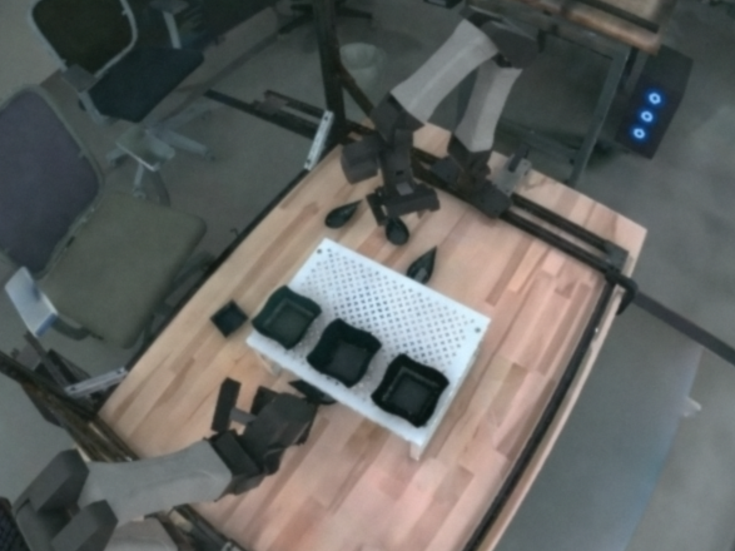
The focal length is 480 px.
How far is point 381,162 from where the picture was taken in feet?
2.765

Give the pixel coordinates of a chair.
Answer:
(50, 173)

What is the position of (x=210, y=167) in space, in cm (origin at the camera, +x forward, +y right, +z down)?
(236.8, -81.8, -57.1)

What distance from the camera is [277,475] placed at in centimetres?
76.9

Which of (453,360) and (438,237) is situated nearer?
(453,360)

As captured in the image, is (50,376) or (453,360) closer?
(453,360)

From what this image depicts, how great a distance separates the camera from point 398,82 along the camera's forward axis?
2.637 metres

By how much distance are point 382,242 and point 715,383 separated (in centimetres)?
160.9

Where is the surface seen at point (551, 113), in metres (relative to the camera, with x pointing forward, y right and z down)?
(2.443, 1.023, -0.923)

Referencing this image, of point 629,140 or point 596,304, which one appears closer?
point 596,304

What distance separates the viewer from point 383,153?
82.3 centimetres

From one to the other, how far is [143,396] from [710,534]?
1.924 meters

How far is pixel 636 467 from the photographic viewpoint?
145.4 cm

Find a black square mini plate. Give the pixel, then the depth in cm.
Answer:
(222, 317), 93.4 cm

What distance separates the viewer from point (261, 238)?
103.5 cm

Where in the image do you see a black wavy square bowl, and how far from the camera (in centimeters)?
[336,346], 72.1 centimeters

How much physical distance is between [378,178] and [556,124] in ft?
5.716

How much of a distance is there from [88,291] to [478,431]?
126.5 cm

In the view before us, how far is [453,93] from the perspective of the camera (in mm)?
2557

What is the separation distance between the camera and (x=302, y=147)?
2.386 m
